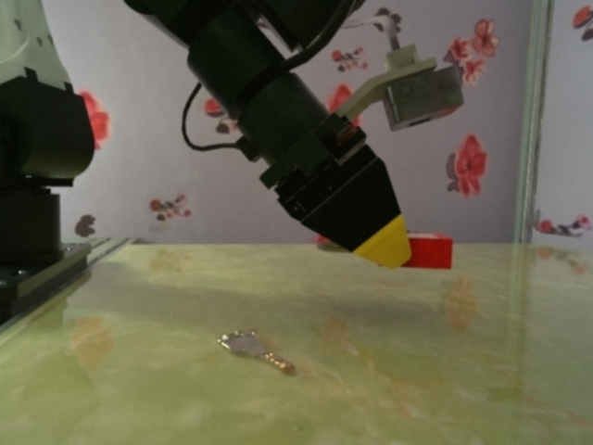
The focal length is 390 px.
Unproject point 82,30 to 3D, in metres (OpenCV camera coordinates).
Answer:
(-0.351, -0.315, 0.616)

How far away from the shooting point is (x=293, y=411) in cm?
15.0

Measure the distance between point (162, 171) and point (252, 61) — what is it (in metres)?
0.457

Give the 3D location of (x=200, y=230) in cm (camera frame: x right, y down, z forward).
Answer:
(-17.1, 1.4, 68.0)

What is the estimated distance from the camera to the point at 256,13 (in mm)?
282

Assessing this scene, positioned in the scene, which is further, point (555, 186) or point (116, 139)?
point (555, 186)

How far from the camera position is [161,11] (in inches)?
9.66

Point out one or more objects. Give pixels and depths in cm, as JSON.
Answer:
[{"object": "grey key", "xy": [245, 343], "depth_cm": 20.6}, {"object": "red padlock", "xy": [434, 250], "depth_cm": 25.3}]

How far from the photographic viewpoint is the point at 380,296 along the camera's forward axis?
1.055 feet

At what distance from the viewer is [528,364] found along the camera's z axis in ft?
0.664

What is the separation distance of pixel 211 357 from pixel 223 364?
11 millimetres

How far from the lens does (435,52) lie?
0.745 metres

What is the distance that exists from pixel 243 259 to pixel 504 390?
333 mm

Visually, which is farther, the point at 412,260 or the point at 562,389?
the point at 412,260

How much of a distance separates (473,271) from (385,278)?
0.118 meters

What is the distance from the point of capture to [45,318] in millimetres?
239

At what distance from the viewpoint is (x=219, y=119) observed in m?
0.672

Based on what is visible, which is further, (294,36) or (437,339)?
(294,36)
